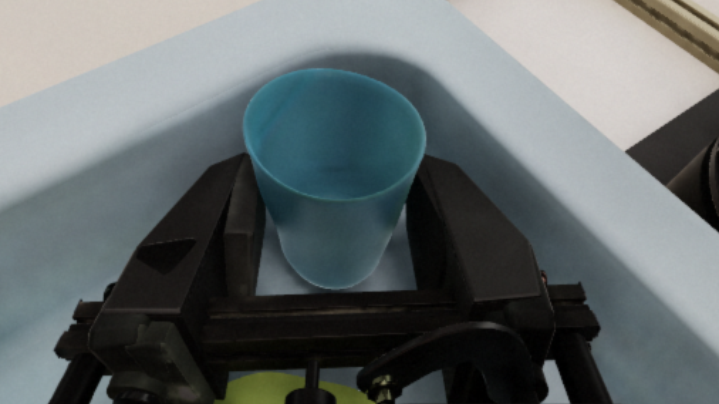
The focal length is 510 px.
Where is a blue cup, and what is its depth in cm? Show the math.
Pixel: (316, 131)
Endpoints: (285, 258), (357, 74)
Apparent size = √((357 − 285)² + (258 − 74)²) = 198 px
Real size ≈ 4.9 cm
Distance = focal length × real size ÷ apparent size = 510 × 4.9 ÷ 198 = 12.6 cm
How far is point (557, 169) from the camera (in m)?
0.106
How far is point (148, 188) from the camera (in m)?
0.122
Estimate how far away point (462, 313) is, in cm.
9.2
